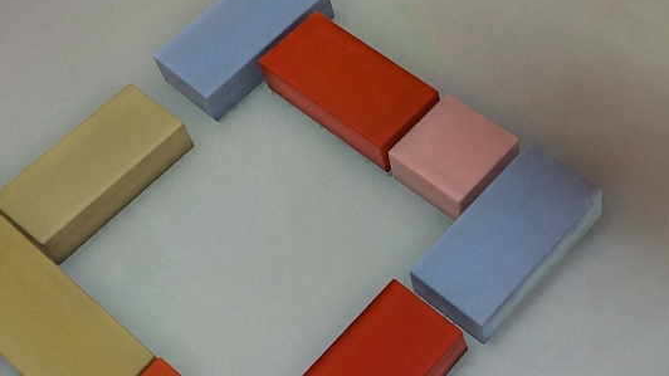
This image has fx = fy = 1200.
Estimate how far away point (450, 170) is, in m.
0.370
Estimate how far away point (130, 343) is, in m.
0.344
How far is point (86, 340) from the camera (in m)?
0.345
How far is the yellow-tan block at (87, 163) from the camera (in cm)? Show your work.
Physical size ≈ 3.0 cm
Edge pixels: (64, 137), (125, 206)
Size in the image = √((125 - 64)² + (206 - 137)²) = 92 px
Distance from the camera = focal length × physical size / size in the image = 1200 × 3.0 / 92 = 39.1 cm
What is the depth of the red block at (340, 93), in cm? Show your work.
Physical size ≈ 3.1 cm
Edge pixels: (318, 124), (373, 48)
Size in the image = √((373 - 318)² + (124 - 48)²) = 94 px
Distance from the camera = focal length × physical size / size in the image = 1200 × 3.1 / 94 = 39.6 cm
